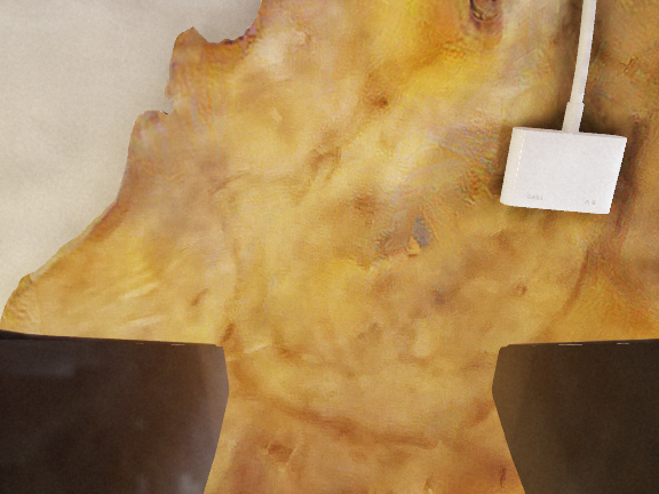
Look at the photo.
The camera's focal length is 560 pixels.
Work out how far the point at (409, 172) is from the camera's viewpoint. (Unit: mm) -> 197 mm
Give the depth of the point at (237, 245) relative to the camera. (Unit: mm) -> 190 mm
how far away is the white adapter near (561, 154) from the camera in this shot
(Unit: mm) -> 187 mm
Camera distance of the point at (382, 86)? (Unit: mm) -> 182 mm
